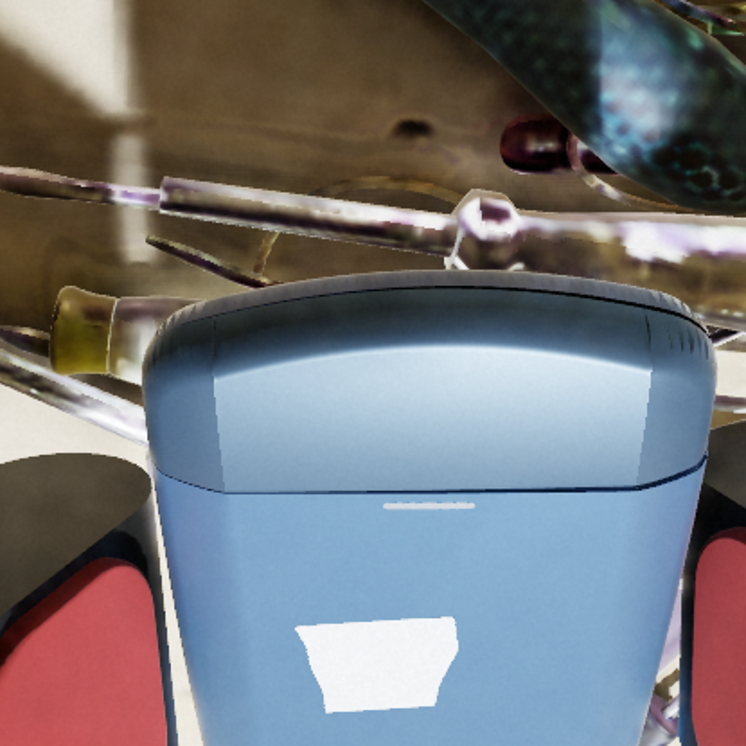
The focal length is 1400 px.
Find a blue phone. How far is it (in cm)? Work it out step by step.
Position in the image: (369, 389)
Edges: (142, 393), (717, 386)
Span in pixels = √((717 − 142)² + (393 − 386)²) = 575 px
Real span ≈ 5.6 cm
Distance = focal length × real span / span in pixels = 1400 × 5.6 / 575 = 13.6 cm
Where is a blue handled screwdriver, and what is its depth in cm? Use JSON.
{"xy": [635, 79], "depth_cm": 17.8}
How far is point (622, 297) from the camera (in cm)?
13.6
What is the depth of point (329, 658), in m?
0.16
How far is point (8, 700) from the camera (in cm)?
13.6
